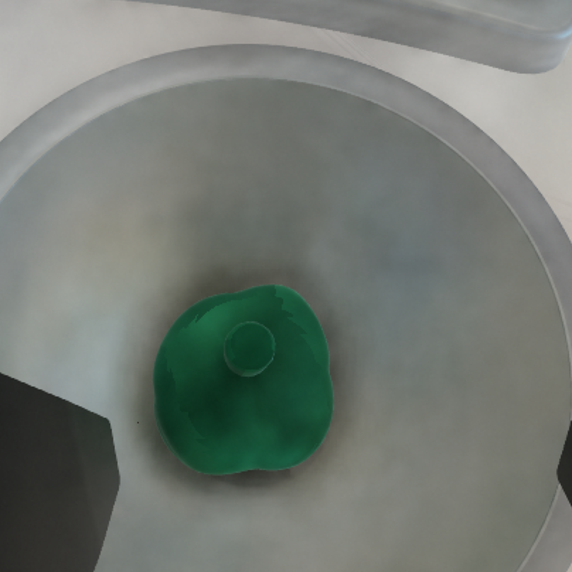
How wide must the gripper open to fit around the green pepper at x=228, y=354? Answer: 4.6 cm
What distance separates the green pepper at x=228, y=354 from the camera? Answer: 15.0 cm
